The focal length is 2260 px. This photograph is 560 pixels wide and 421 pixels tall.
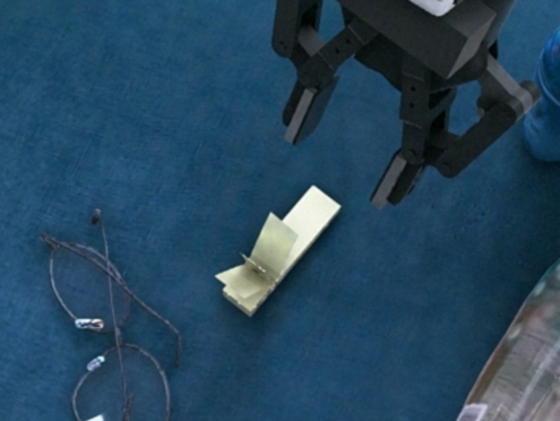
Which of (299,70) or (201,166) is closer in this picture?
(299,70)

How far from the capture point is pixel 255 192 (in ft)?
3.933

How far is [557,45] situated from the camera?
1122 millimetres

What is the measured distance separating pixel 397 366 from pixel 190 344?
0.353 feet

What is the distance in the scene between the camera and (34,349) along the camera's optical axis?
116.7 cm

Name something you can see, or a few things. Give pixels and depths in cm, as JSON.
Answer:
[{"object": "eyeglasses", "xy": [109, 417], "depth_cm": 115.3}, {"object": "yellow sticky notes", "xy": [249, 289], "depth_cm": 113.7}]

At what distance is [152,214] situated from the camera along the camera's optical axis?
1193 millimetres

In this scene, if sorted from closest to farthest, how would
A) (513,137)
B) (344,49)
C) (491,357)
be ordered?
1. (344,49)
2. (491,357)
3. (513,137)

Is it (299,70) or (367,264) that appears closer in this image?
(299,70)

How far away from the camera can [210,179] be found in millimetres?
1201

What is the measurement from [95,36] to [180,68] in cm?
5.0

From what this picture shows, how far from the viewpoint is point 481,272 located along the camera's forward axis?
1.188 metres

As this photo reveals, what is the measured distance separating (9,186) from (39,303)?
67mm

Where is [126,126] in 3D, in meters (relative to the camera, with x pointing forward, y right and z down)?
(1.209, -0.082, -0.045)

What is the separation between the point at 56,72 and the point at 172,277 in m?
0.132

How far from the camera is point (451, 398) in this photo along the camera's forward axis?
45.84 inches

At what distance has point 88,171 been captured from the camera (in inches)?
47.24

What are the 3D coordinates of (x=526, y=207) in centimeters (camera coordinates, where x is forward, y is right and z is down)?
(120.1, 13.1, -0.2)
